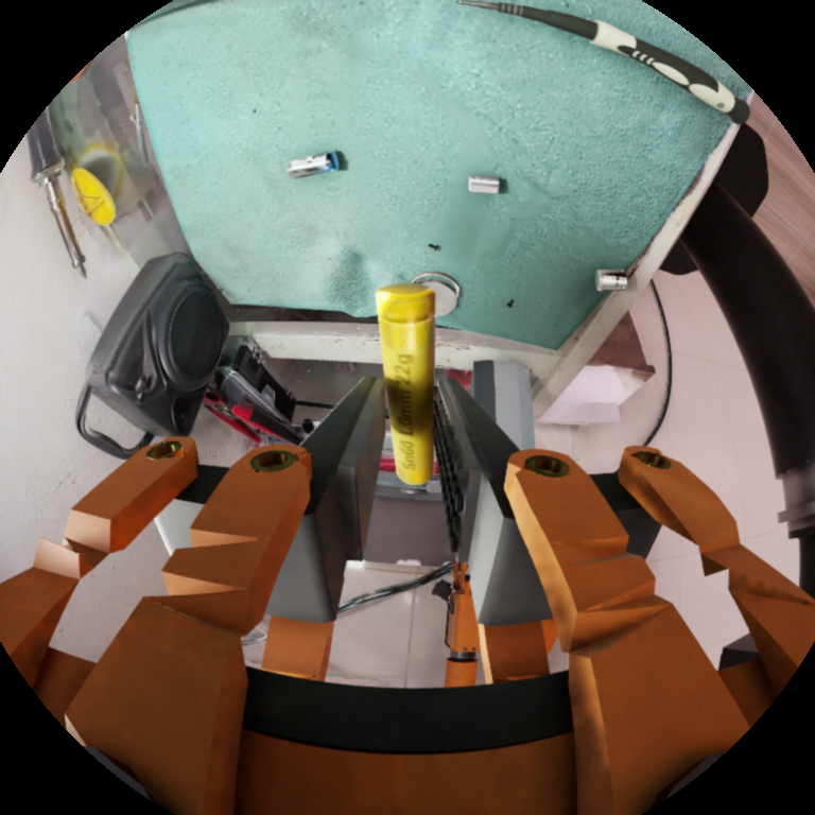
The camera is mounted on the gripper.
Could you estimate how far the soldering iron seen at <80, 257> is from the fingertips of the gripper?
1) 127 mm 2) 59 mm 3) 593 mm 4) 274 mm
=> 4)
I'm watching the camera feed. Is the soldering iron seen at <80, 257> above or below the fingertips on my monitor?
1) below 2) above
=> 2)
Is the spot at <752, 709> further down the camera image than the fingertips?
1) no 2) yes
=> 2)
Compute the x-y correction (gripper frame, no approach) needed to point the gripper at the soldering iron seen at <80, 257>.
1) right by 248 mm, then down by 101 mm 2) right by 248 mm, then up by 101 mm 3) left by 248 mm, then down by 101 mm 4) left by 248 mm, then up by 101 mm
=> 4)
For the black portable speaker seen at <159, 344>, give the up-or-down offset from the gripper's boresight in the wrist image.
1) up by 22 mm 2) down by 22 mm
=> 1)
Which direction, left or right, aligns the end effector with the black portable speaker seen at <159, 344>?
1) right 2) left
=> 2)
